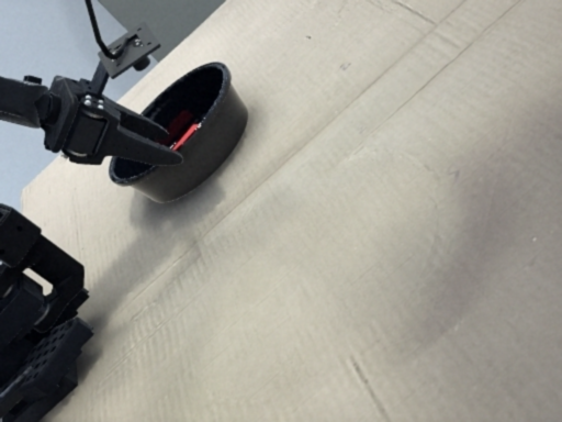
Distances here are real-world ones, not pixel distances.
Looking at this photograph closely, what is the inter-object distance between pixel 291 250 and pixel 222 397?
111mm

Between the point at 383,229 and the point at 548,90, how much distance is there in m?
0.125

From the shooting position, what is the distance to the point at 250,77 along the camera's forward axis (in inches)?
32.64

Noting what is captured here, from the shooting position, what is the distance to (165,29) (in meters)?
2.456

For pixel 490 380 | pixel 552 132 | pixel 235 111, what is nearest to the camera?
pixel 490 380

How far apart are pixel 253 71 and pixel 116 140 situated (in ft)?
0.711

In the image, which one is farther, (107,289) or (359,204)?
(107,289)

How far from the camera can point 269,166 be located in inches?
26.78

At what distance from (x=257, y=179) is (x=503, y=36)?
8.45 inches

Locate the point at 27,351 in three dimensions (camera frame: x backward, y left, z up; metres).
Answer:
(-0.668, 0.194, -0.107)

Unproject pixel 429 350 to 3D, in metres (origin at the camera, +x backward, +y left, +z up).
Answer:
(-0.432, -0.074, -0.069)

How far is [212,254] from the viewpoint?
0.648 meters

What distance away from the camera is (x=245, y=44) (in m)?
0.899

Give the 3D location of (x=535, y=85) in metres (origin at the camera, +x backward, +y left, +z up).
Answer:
(-0.519, -0.152, 0.075)

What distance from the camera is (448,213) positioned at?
0.493 m

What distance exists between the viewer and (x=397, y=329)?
45.8cm

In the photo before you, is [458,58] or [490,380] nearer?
[490,380]

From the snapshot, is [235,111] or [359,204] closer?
[359,204]

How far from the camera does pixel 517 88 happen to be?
529mm

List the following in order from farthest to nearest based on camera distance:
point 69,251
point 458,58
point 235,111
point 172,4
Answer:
point 172,4 > point 69,251 > point 235,111 > point 458,58

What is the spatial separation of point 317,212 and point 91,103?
7.54 inches

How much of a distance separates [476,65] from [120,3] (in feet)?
6.450

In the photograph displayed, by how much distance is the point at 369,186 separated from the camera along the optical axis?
1.859 ft
